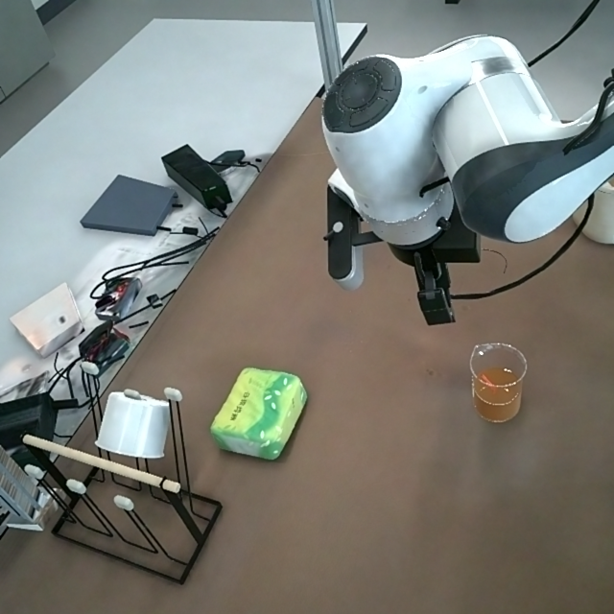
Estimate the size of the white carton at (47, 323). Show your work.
Actual size ≈ 11.3 cm
Edges: (25, 339), (76, 305)
Apparent size = √((76 − 25)² + (339 − 305)²) = 61 px
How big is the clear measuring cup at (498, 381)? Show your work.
Actual size ≈ 11.7 cm
Edges: (498, 343), (498, 421)
Apparent size = 421 − 343 = 78 px
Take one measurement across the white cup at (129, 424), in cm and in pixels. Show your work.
Actual size ≈ 8.7 cm
Edges: (102, 420), (166, 430)
Apparent size = √((166 − 102)² + (430 − 420)²) = 65 px
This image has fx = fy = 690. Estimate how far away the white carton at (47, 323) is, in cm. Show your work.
Depth = focal length × actual size / apparent size = 690 × 11.3 / 61 = 127.8 cm
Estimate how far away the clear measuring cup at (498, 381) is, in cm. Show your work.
Depth = focal length × actual size / apparent size = 690 × 11.7 / 78 = 103.5 cm
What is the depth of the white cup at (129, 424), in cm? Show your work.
Depth = focal length × actual size / apparent size = 690 × 8.7 / 65 = 92.4 cm
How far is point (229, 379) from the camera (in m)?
1.17
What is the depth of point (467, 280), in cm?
123.1
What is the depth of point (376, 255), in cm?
131.6
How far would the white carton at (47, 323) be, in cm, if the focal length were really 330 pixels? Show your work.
Depth = focal length × actual size / apparent size = 330 × 11.3 / 61 = 61.1 cm
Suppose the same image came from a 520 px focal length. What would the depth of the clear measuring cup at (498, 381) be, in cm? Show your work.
Depth = focal length × actual size / apparent size = 520 × 11.7 / 78 = 78.0 cm
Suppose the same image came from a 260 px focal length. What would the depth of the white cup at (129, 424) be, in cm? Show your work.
Depth = focal length × actual size / apparent size = 260 × 8.7 / 65 = 34.8 cm
